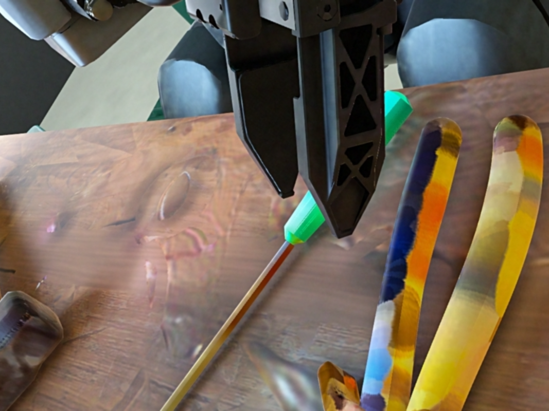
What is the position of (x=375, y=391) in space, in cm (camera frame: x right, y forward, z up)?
(3.2, 24.0, -5.9)

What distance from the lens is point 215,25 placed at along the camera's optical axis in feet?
0.754

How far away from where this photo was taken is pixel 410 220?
10.49 inches

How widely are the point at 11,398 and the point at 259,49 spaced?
0.800ft

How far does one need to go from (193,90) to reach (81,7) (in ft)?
1.356

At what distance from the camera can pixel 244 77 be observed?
0.865 feet

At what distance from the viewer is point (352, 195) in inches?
9.87

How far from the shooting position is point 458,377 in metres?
0.227

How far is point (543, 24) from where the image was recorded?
0.422m

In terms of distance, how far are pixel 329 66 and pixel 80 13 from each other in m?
0.072

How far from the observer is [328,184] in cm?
23.8

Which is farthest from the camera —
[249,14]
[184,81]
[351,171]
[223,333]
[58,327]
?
[184,81]

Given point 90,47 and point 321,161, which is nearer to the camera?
point 90,47

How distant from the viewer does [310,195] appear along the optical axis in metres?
0.322

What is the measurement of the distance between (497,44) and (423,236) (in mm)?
191

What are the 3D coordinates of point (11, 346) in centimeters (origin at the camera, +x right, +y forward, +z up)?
(-13.5, 39.1, -7.2)

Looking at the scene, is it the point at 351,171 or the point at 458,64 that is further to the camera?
the point at 458,64
